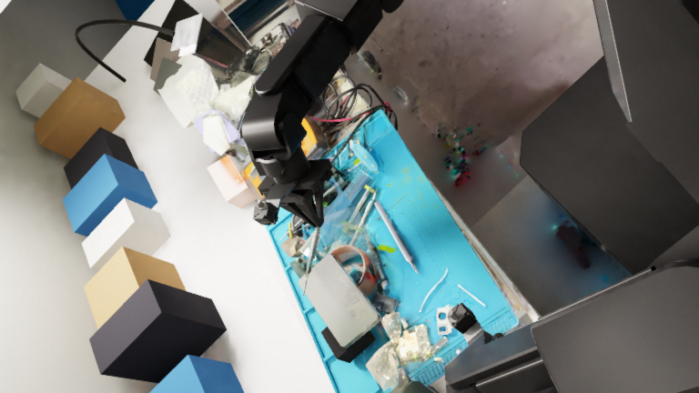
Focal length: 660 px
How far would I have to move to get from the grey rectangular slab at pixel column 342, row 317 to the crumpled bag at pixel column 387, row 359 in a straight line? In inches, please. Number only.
3.6
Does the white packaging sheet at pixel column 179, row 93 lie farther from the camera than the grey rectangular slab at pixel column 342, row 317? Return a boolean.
true
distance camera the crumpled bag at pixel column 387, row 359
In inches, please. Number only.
38.6
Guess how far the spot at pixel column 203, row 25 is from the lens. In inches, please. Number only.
61.2
